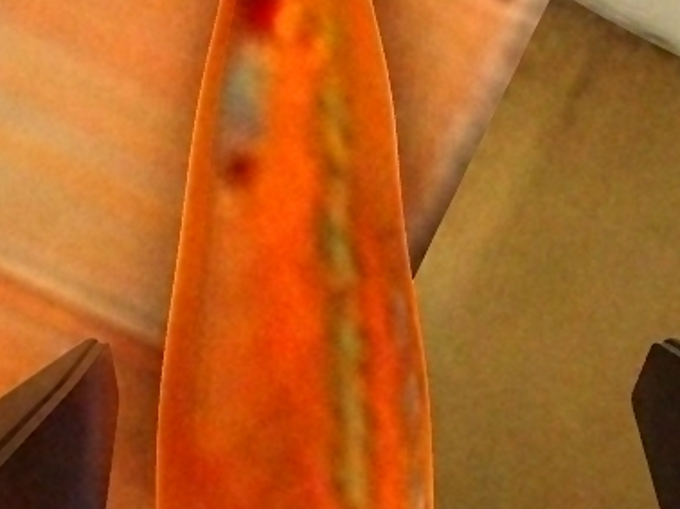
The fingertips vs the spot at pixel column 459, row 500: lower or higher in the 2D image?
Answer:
Higher
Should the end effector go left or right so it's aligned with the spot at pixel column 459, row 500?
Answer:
right
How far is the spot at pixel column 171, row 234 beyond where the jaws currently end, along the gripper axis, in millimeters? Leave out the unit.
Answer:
22
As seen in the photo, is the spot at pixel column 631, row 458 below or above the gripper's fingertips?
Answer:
Below
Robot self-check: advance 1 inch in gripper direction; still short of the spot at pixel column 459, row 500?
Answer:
Yep
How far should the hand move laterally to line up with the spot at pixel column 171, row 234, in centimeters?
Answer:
2.5 to the left
